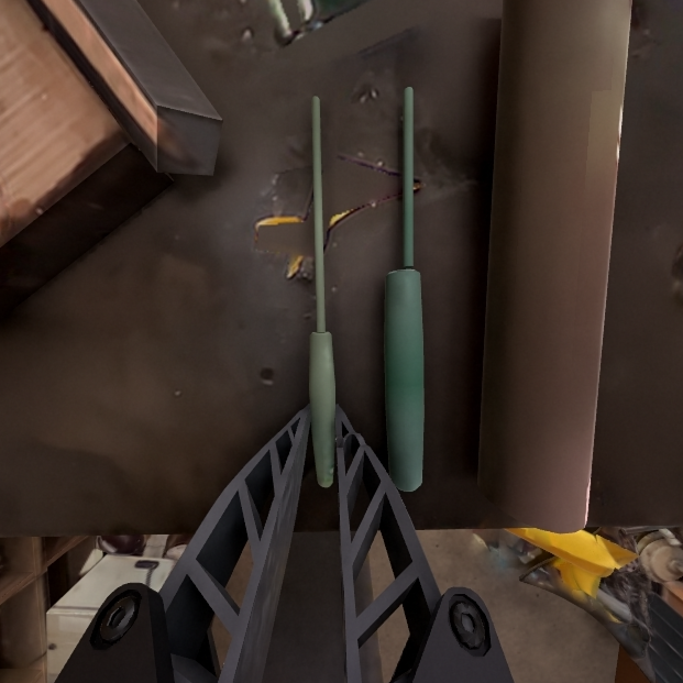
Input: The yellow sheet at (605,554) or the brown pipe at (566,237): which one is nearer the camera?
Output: the brown pipe
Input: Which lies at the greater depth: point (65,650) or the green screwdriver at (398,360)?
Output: point (65,650)
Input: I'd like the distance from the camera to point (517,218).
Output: 76 millimetres
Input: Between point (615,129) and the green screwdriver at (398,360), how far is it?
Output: 93 millimetres
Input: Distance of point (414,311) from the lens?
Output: 86 millimetres
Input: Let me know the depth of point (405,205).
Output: 92 millimetres
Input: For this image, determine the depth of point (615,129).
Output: 67 millimetres
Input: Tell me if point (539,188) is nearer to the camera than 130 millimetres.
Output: yes
